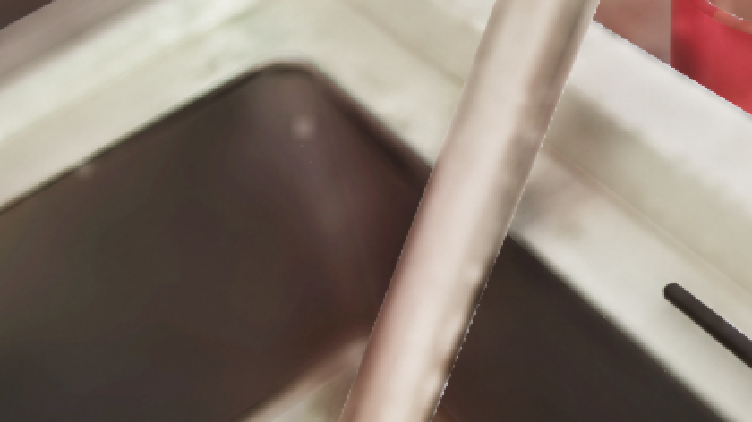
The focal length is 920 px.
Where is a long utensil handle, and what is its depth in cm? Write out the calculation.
Pixel: (536, 63)
Edges: (383, 301), (465, 334)
Size in pixels = sqrt((465 - 383)^2 + (334 - 301)^2) = 88 px
True size: about 2.4 cm
Distance from the camera = focal length * true size / size in pixels = 920 * 2.4 / 88 = 25.1 cm
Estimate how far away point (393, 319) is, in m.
0.244
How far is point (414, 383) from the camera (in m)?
0.239
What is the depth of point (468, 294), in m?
0.238
